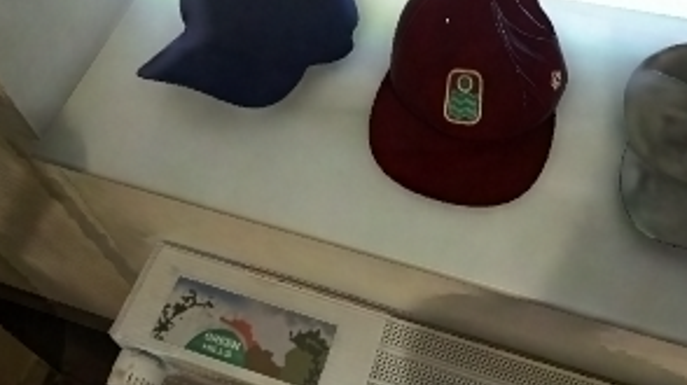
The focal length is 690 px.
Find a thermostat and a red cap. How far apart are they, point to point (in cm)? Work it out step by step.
Thermostat: pixel (125, 376), depth: about 76.3 cm
Red cap: pixel (463, 143), depth: about 70.1 cm
Gap in the image plane: about 44.9 cm
Depth gap = 76.3 - 70.1 = 6.2 cm
Total distance = sqrt(gap in the image plane^2 + depth gap^2) = sqrt(44.9^2 + 6.2^2) = 45.3 cm
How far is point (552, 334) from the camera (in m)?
0.716
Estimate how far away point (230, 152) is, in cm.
70.9
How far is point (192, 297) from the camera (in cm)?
79.7
